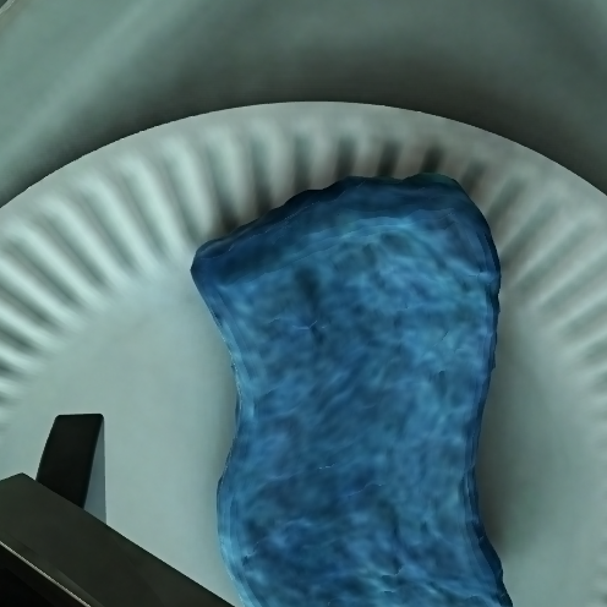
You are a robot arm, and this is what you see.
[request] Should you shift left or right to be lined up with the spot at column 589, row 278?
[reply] right
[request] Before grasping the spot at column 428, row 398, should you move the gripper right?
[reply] yes
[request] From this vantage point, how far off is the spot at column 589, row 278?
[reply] 24.3 centimeters
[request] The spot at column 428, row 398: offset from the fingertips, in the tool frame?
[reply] 2.6 centimeters right, 2.1 centimeters down and 6.5 centimeters forward
